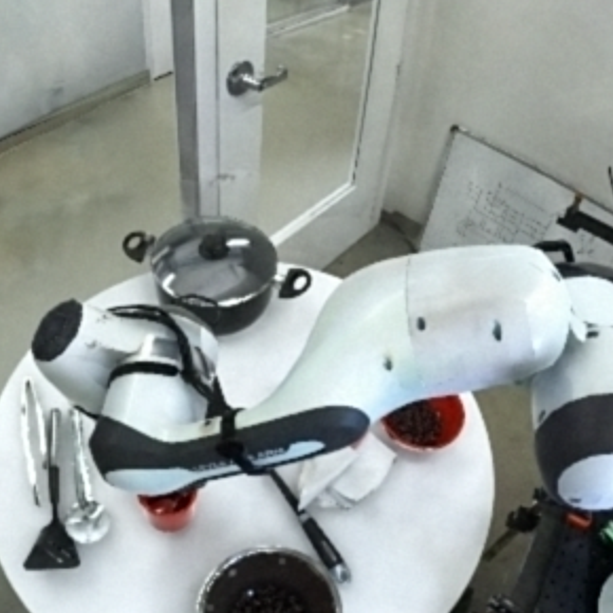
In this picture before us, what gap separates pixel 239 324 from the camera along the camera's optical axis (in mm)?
1154

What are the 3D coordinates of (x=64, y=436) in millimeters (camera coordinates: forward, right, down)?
(984, -414, 226)

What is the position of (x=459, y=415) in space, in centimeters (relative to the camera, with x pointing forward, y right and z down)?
(106.2, 27.6, 18.8)

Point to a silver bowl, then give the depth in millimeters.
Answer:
(305, 580), 831 millimeters

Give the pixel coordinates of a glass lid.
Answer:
[220, 261]

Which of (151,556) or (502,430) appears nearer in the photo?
(151,556)

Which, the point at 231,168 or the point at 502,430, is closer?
the point at 231,168

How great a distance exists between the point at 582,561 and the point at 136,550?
68.3 centimetres

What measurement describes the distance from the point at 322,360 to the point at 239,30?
1.101 meters

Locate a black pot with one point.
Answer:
(239, 318)

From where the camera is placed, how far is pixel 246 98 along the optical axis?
1461 mm

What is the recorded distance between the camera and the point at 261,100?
1515 millimetres

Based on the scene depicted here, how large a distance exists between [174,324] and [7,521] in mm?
579

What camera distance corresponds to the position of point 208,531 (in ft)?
2.971

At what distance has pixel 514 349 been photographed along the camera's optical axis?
40.3cm

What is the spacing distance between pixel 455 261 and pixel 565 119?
1.735 m

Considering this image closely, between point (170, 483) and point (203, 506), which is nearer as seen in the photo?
point (170, 483)

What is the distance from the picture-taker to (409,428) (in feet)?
3.489

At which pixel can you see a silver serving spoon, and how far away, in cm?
(96,521), 88.3 cm

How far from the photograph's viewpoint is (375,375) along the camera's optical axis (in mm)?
436

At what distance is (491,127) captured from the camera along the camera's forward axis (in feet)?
6.793
